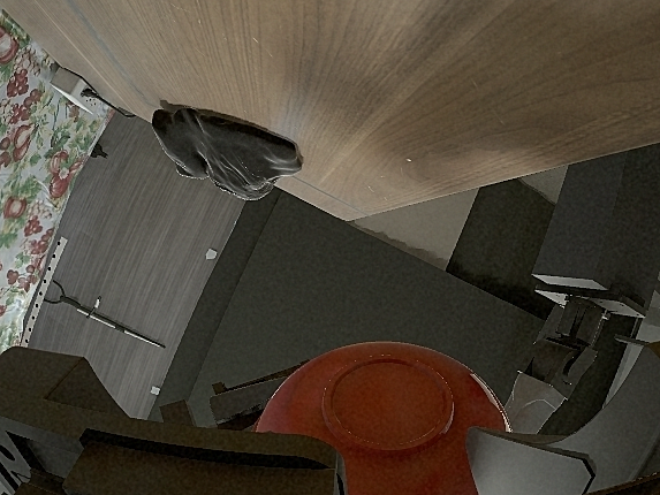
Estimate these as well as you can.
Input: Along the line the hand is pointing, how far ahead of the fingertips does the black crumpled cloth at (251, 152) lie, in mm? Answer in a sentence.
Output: In the pointing direction, the distance still to close between the jaws and the black crumpled cloth at (251, 152) is 405 millimeters.
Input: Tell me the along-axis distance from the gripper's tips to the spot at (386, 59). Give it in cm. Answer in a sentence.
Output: The remaining forward travel before the fingers are even with the spot at (386, 59) is 14.4 centimeters.
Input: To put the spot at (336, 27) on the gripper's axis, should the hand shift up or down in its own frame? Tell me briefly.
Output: The gripper should go up.
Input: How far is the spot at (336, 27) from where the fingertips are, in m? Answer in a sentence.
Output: The Euclidean distance from the gripper fingertips to the spot at (336, 27) is 0.213 meters.
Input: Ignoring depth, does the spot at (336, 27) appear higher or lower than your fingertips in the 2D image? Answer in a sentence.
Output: The spot at (336, 27) is higher in the 2D image.
